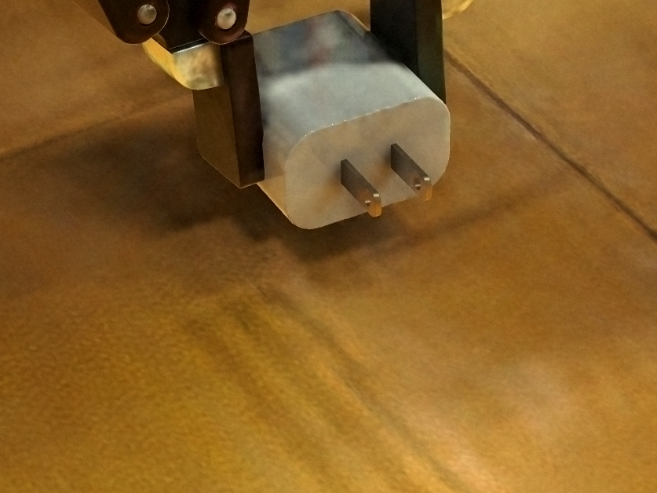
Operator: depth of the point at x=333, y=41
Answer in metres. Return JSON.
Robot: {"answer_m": 0.676}
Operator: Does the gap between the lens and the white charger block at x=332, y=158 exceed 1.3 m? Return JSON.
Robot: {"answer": false}
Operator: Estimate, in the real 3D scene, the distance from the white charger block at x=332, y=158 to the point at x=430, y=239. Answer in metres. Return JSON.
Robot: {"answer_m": 0.037}
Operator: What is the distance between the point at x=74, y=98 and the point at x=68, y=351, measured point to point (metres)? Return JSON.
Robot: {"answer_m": 0.097}
